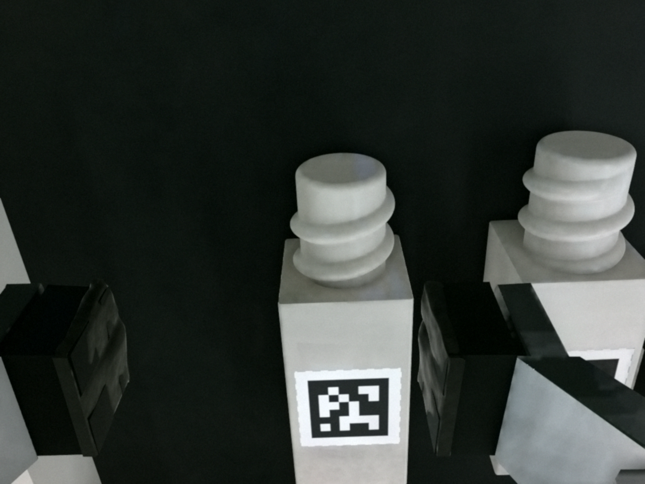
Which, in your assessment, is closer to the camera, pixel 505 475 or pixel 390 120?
pixel 390 120

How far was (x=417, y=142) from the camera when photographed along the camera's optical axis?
144 mm

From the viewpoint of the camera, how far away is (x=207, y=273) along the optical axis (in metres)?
0.16

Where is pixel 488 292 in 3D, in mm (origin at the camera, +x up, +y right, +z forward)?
(-7, 23, 81)

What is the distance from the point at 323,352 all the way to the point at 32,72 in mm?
93

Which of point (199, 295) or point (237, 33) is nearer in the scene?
point (237, 33)

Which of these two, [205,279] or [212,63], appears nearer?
[212,63]

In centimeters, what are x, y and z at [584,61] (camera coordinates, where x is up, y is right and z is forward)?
(4.1, 6.0, 13.4)

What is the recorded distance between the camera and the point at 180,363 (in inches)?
7.00

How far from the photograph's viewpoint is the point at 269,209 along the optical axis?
6.01 inches

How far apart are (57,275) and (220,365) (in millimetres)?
53

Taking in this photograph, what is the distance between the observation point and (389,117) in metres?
0.14

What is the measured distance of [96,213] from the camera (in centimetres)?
15.3

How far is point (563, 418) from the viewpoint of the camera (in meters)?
0.07

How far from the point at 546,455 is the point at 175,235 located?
11.2cm

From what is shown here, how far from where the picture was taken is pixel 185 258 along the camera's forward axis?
0.524 ft

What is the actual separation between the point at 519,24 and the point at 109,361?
0.357 ft

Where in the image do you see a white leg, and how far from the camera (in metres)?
(330, 282), 0.134 metres
